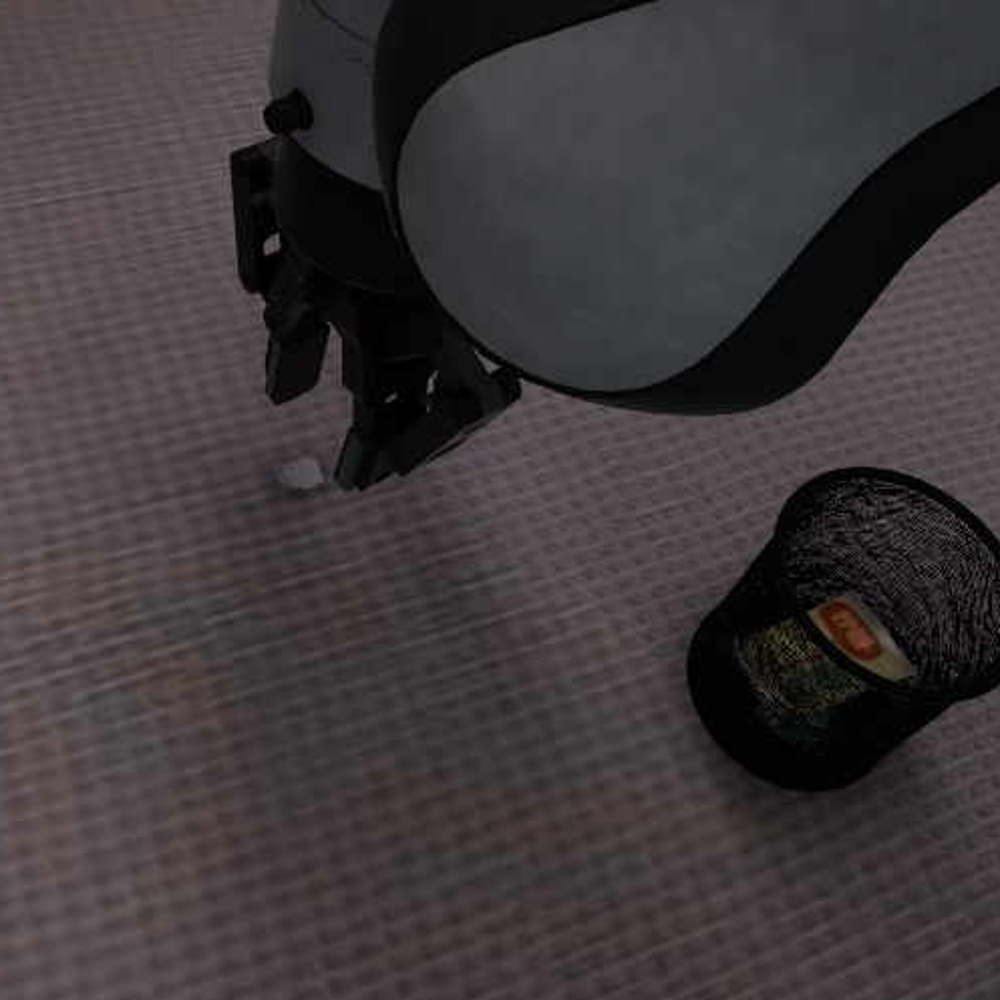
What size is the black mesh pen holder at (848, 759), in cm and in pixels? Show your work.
True size ≈ 12.8 cm
Edge pixels: (700, 720), (985, 527)
Size in pixels = √((985 - 700)² + (720 - 527)²) = 344 px
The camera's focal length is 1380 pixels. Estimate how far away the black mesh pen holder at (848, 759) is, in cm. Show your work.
Depth = focal length × true size / size in pixels = 1380 × 12.8 / 344 = 51.3 cm
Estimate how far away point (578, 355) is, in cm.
24.0
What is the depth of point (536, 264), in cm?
23.1
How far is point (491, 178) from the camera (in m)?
0.228
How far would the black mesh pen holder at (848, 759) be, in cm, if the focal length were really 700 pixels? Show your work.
Depth = focal length × true size / size in pixels = 700 × 12.8 / 344 = 26.0 cm
